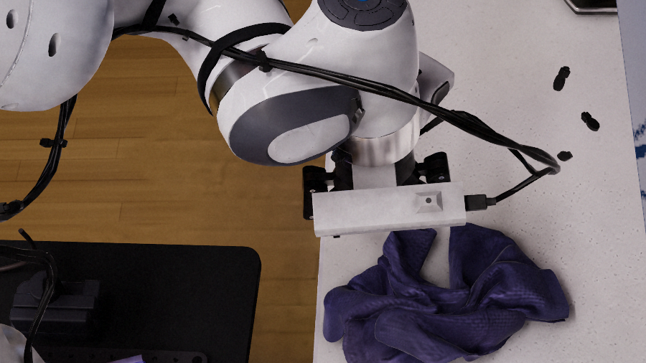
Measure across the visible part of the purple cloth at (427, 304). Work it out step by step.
True size ≈ 22.7 cm
Opposite edges: (343, 352), (522, 251)
Size in pixels = √((522 − 343)² + (352 − 251)²) = 206 px
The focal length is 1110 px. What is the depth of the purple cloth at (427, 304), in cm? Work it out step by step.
Distance = focal length × true size / size in pixels = 1110 × 22.7 / 206 = 122.3 cm
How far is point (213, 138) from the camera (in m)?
2.47
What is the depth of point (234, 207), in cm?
236.4
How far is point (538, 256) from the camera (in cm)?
125.3
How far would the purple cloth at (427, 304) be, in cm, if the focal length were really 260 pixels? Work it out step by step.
Distance = focal length × true size / size in pixels = 260 × 22.7 / 206 = 28.7 cm
